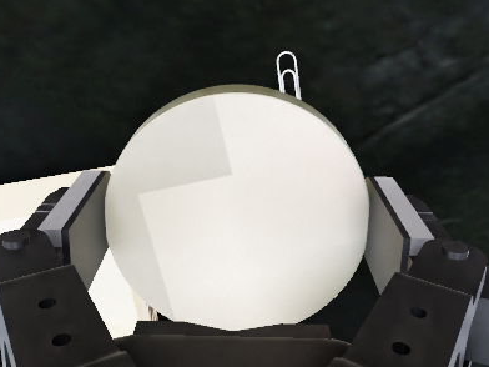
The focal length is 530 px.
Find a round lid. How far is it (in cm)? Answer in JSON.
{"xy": [231, 234], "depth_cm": 14.4}
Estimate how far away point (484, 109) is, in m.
0.209
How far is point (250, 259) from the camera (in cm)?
14.6
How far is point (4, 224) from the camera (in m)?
0.193
